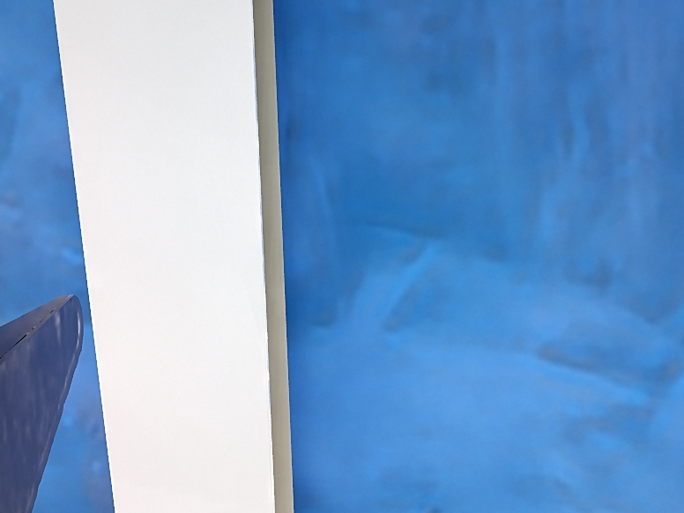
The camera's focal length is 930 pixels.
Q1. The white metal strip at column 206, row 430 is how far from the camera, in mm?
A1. 259 millimeters.

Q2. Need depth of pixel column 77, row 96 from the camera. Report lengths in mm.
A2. 223 millimeters.

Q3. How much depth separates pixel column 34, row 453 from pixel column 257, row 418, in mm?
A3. 155 millimeters.

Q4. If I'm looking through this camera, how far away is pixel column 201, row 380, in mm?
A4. 253 millimeters.

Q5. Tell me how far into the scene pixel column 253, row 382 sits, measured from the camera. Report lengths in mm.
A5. 255 millimeters.

